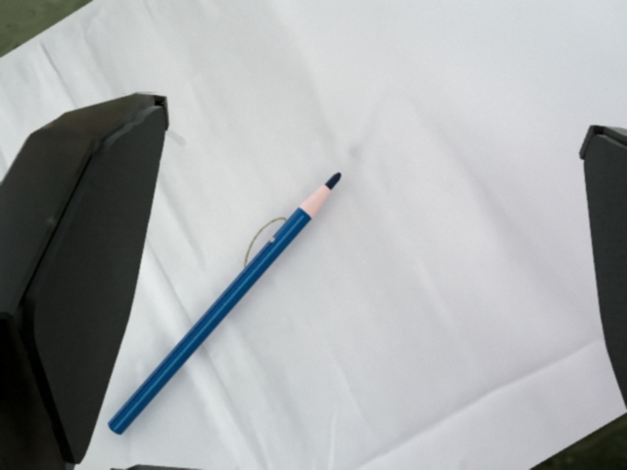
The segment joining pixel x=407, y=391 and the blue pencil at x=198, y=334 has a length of 8.3 cm.
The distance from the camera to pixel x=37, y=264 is 6.3 cm.
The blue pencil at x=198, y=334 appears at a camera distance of 26.9 cm.
